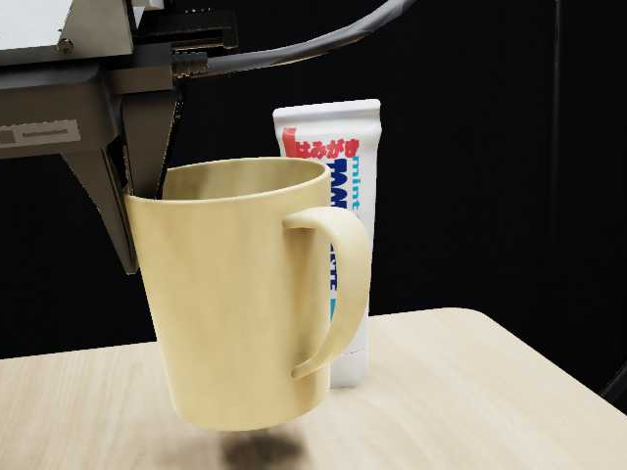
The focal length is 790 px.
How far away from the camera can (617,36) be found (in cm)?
134.3

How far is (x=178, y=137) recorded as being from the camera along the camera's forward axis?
1.28 m

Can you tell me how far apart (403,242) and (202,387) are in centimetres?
109.3

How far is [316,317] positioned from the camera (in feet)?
1.08

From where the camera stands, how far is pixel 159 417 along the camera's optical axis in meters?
0.41

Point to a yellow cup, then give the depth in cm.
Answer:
(209, 244), 29.9 cm

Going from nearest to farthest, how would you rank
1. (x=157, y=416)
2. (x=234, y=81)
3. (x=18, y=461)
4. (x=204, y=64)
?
(x=204, y=64) < (x=18, y=461) < (x=157, y=416) < (x=234, y=81)

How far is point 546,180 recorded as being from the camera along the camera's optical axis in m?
1.37

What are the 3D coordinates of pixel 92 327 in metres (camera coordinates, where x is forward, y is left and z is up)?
(1.374, 0.382, -0.160)

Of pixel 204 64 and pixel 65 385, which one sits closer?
pixel 204 64

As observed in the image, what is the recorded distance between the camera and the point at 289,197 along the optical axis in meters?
0.30

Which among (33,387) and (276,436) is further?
(33,387)

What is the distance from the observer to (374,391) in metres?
0.43

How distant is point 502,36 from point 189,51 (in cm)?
107.5

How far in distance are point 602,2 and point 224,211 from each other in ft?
4.02

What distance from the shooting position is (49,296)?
4.489 feet

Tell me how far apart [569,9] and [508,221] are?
37.8 cm

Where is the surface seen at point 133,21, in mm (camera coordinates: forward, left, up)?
(243, 55, 66)
